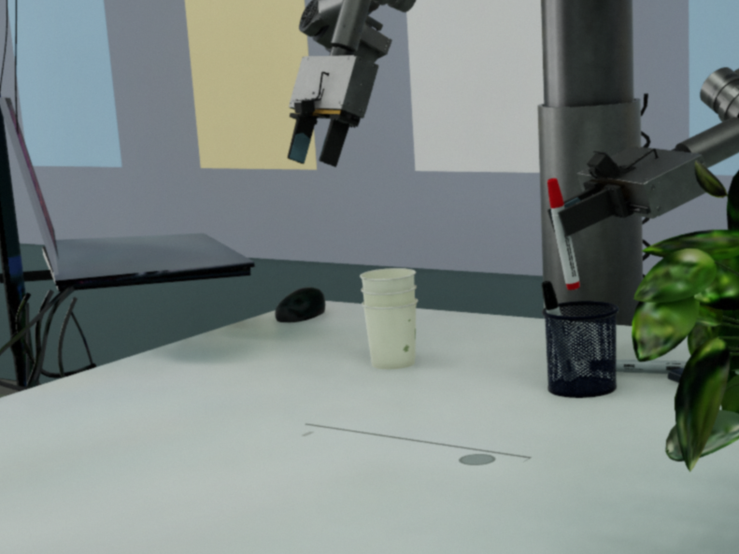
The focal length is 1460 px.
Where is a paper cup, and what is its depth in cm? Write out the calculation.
Position in the image: (389, 344)
Edge pixels: (389, 307), (394, 368)
Size in the image = √((394 − 389)² + (368 − 307)²) = 61 px
True size ≈ 8.4 cm
Distance from the camera = focal length × true size / size in the image = 1460 × 8.4 / 61 = 201.0 cm
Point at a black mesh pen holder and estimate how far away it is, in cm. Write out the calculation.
Position in the image: (591, 387)
Edge pixels: (546, 349), (616, 349)
Size in the image = 616 − 546 = 70 px
True size ≈ 8.9 cm
Distance from the camera = focal length × true size / size in the image = 1460 × 8.9 / 70 = 185.6 cm
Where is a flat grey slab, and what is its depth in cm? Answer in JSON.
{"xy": [184, 250], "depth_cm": 227.8}
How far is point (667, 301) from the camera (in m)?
1.133
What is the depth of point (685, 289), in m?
1.125
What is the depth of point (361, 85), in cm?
218.2
